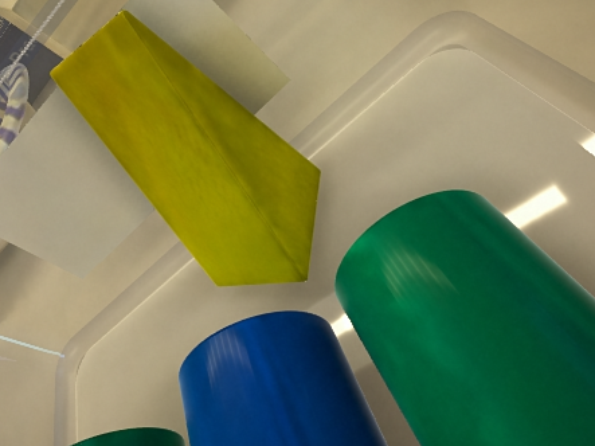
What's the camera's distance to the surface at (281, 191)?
0.096 m

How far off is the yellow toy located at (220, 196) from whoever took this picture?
0.091 m

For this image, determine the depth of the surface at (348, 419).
0.065 m

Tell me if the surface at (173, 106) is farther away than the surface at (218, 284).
no

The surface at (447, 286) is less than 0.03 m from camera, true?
no

